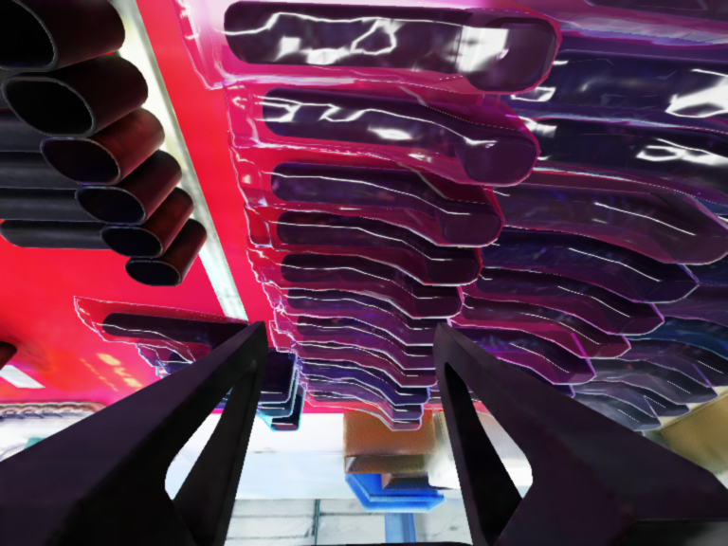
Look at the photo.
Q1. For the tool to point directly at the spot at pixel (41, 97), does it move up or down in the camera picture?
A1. up

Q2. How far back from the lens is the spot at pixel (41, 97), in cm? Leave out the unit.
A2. 13.7

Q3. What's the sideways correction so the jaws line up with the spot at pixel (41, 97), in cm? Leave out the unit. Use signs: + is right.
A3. -13.7

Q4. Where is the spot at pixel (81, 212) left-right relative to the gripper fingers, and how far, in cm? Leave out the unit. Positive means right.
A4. -17.3

